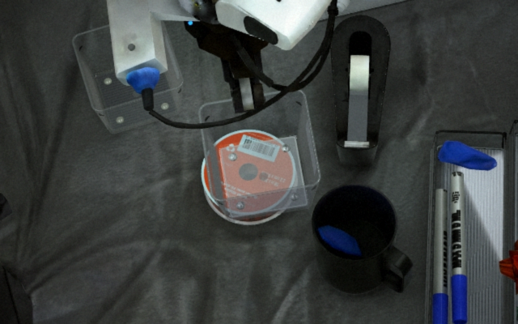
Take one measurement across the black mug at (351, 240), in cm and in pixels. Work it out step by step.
Physical span ≈ 8.0 cm
Opposite edges: (314, 245), (396, 236)
Span in pixels = √((396 − 314)² + (245 − 236)²) = 82 px
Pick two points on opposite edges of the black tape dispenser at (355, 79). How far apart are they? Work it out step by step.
Physical span ≈ 16.3 cm
Opposite edges: (345, 165), (364, 15)
Span in pixels = √((364 − 345)² + (165 − 15)²) = 151 px
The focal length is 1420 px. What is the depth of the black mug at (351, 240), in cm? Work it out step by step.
Depth = focal length × physical span ÷ span in pixels = 1420 × 8.0 ÷ 82 = 138.5 cm
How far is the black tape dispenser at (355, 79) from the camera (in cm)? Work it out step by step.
Depth = focal length × physical span ÷ span in pixels = 1420 × 16.3 ÷ 151 = 153.3 cm
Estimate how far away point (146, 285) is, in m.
1.462
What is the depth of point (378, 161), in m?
1.507
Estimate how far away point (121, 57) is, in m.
1.133
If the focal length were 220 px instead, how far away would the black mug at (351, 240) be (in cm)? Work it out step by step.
Depth = focal length × physical span ÷ span in pixels = 220 × 8.0 ÷ 82 = 21.5 cm
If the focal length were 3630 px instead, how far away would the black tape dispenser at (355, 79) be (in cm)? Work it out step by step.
Depth = focal length × physical span ÷ span in pixels = 3630 × 16.3 ÷ 151 = 391.8 cm
